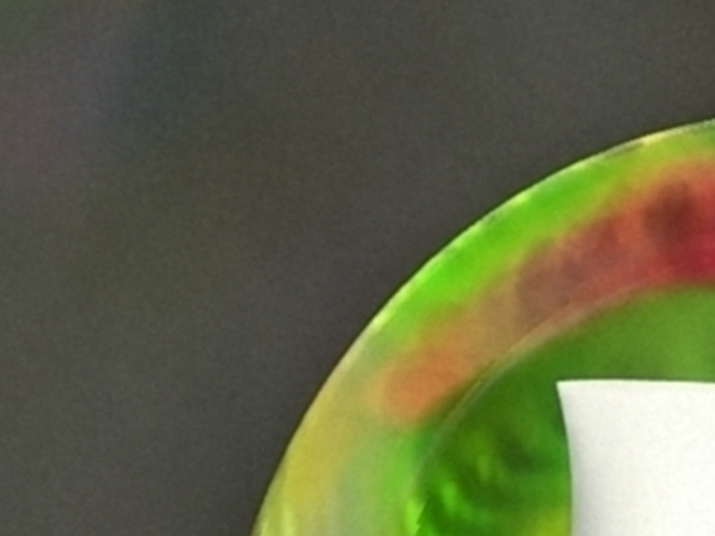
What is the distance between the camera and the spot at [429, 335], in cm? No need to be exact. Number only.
23
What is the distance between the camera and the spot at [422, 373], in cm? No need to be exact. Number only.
24
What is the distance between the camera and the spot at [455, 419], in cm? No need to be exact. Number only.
24
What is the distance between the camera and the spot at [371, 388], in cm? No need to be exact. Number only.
23
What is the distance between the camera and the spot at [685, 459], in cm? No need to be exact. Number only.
19
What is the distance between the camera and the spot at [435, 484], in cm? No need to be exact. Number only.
24
